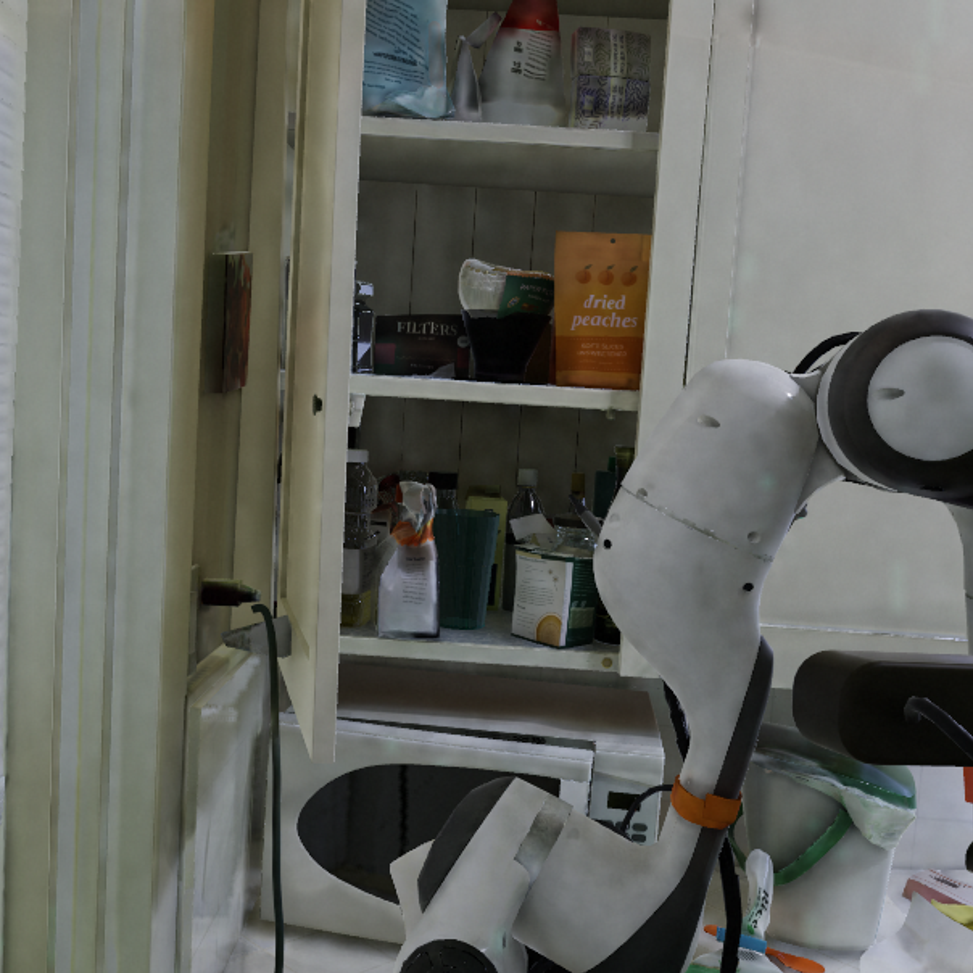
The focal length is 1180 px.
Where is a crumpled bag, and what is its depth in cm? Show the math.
Pixel: (413, 577)
Edge pixels: (405, 482), (405, 637)
Size in the image = 637 - 482 = 155 px
Actual size: about 18.9 cm
Depth = focal length * actual size / size in the image = 1180 * 18.9 / 155 = 143.9 cm
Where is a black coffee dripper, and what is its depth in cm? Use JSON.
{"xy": [509, 361], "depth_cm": 142.2}
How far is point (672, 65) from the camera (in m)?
1.267
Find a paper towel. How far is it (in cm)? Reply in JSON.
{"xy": [922, 972], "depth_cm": 139.2}
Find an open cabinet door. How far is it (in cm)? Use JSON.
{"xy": [339, 47], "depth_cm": 90.4}
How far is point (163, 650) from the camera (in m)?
0.992
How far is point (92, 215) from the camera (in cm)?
95.6
